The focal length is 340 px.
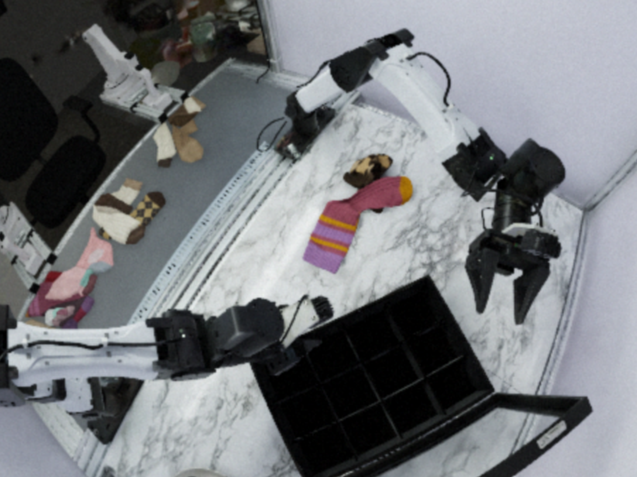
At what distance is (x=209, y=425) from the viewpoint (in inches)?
22.22

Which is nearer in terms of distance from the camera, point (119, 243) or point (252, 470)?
point (252, 470)

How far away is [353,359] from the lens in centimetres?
59.6

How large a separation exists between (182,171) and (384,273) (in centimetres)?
59.4

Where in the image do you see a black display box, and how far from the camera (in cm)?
(400, 395), 55.5 cm

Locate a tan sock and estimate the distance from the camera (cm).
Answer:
(185, 143), 90.2 cm

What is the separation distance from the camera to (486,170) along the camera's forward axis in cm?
43.1

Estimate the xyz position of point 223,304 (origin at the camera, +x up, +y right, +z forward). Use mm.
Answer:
(-133, -197, 676)

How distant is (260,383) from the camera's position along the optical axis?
1.721 ft

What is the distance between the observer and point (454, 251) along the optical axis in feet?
2.23

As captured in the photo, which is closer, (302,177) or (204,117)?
(302,177)

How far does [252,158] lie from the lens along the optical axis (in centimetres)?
84.8

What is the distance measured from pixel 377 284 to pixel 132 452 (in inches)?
25.23

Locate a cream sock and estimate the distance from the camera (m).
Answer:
[130,191], 0.848 m

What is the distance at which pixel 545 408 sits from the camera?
317 millimetres

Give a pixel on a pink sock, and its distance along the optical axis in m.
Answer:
(69, 285), 0.731 m

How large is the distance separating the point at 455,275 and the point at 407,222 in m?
0.16

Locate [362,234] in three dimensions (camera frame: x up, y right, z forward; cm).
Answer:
(0.8, 9.3, 71.8)

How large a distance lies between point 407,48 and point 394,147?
39.7 centimetres

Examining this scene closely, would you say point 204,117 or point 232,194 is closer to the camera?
point 232,194

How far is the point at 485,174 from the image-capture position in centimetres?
43.0
